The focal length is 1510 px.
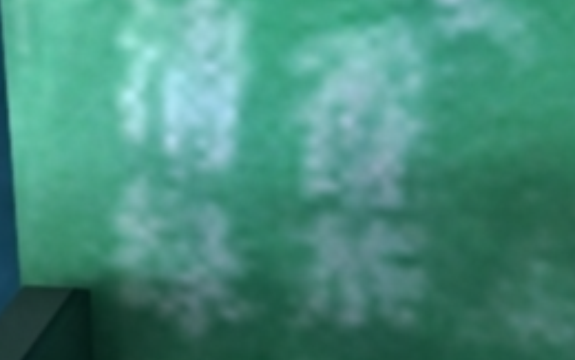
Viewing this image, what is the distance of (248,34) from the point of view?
135mm

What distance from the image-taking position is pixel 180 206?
14.1cm

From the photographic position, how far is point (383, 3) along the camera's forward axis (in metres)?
0.131

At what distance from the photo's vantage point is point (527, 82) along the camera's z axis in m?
0.127

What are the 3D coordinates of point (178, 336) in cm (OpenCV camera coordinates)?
(-1.0, 1.5, 14.4)

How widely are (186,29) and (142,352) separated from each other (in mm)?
32

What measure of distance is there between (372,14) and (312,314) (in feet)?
0.092

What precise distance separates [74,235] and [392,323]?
0.106 ft

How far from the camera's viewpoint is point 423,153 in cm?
13.1

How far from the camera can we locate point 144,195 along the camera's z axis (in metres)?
0.142

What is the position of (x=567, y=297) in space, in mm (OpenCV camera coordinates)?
(24, 10, 127)

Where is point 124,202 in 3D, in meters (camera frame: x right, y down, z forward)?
(-0.015, 0.002, 0.143)

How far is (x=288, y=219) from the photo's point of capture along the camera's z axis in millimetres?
137

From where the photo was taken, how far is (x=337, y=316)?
13.7cm

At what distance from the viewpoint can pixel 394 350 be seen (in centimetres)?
13.5
